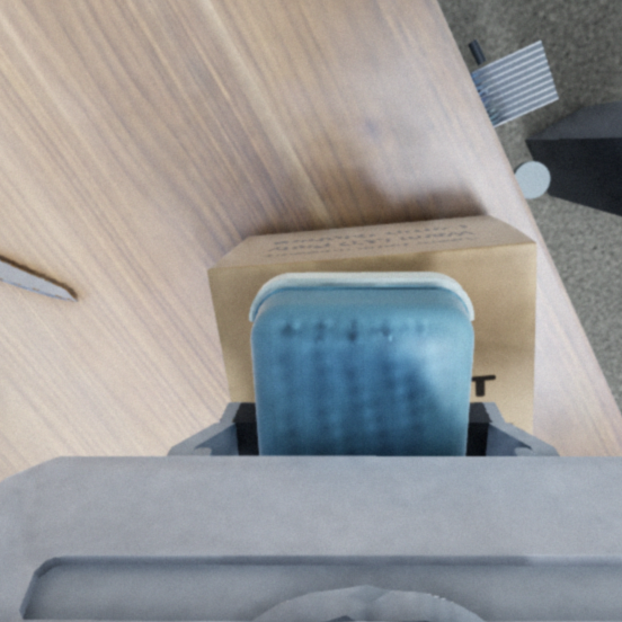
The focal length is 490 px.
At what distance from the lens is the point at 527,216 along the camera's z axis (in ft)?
0.943

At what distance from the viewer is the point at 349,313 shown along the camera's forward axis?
15.2cm

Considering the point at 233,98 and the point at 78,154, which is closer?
the point at 233,98

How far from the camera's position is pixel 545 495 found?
0.126 metres

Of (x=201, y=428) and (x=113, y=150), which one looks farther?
(x=201, y=428)

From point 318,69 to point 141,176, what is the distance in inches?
4.89

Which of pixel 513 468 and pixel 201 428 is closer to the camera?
pixel 513 468

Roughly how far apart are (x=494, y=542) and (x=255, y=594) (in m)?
0.055

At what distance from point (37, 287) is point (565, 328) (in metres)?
0.340

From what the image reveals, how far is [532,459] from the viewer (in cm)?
14.1

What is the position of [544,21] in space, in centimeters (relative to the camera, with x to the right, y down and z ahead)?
(49.1, -60.5, 97.4)

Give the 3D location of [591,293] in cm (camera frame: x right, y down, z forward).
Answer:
(68.3, -4.2, 114.3)

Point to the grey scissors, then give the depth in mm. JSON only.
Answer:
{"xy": [9, 274], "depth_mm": 332}

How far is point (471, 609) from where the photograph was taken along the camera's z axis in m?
0.101

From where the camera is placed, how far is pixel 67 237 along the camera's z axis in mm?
327

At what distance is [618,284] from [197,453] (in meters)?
1.244

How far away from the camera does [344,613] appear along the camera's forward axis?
0.278 feet

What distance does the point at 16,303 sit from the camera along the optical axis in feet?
1.138
